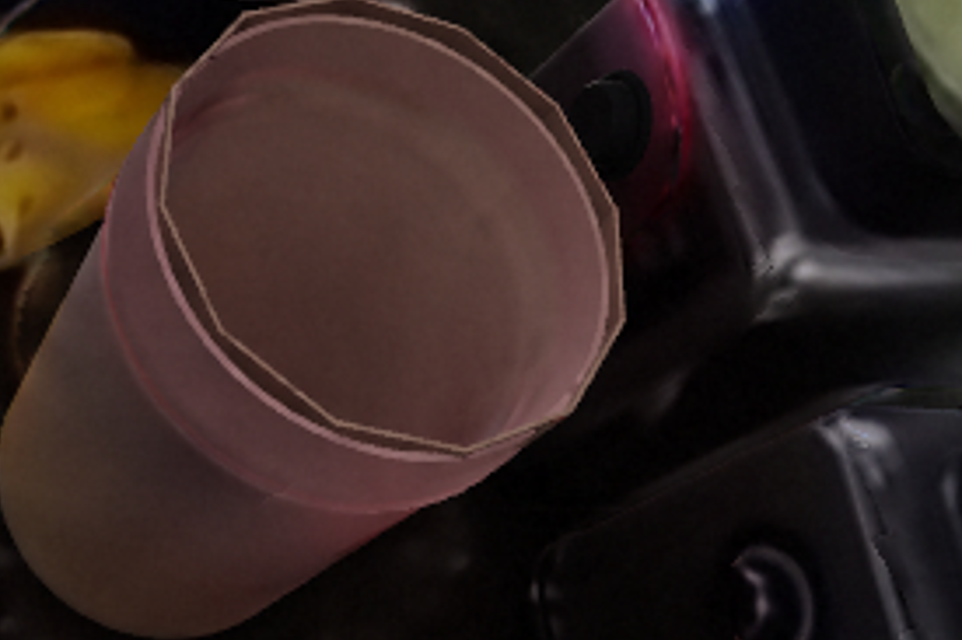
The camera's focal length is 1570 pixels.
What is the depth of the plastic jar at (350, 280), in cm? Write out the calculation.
Physical size ~ 25.7 cm
Endpoints: (118, 629), (500, 56)
Apparent size = sqrt((500 - 118)**2 + (629 - 56)**2) = 689 px
Distance = focal length * physical size / apparent size = 1570 * 25.7 / 689 = 58.6 cm
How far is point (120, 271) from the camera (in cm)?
45.7
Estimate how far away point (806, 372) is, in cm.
61.9
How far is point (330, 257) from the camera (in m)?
0.611
